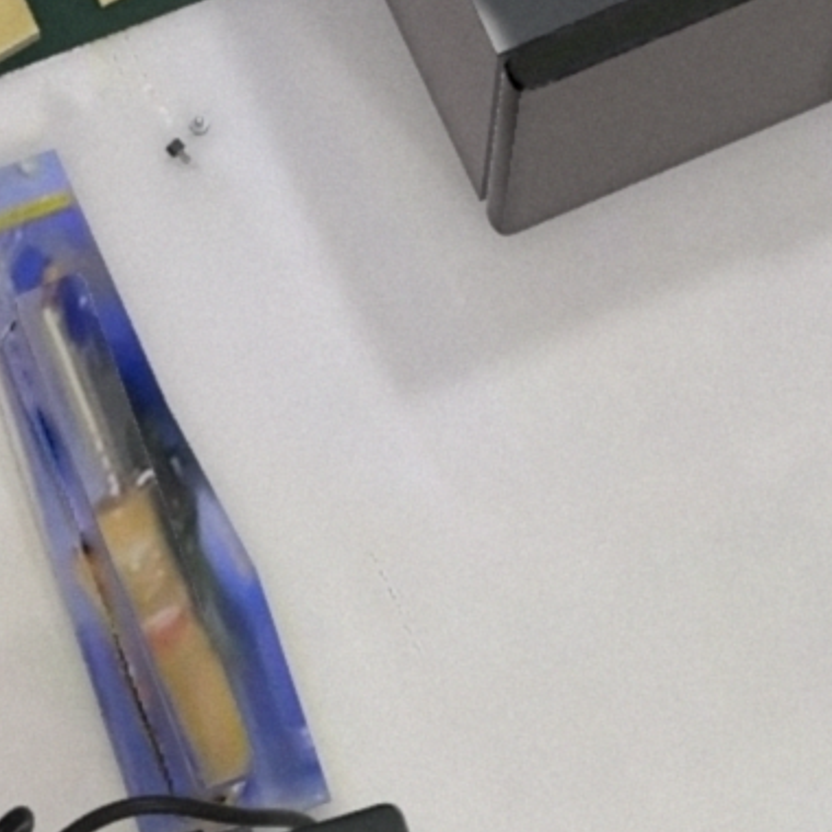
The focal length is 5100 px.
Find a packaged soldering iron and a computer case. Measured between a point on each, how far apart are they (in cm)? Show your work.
Packaged soldering iron: pixel (123, 533), depth ≈ 197.8 cm
Computer case: pixel (690, 31), depth ≈ 186.1 cm
Offset across the image ≈ 27.5 cm
Depth offset = 197.8 − 186.1 = 11.7 cm
Total distance = √(offset across the image² + depth offset²) = √(27.5² + 11.7²) = 29.9 cm
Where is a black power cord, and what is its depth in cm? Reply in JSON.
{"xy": [287, 817], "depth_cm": 187.6}
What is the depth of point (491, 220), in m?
2.016
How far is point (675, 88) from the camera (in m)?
1.922
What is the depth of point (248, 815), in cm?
185.0
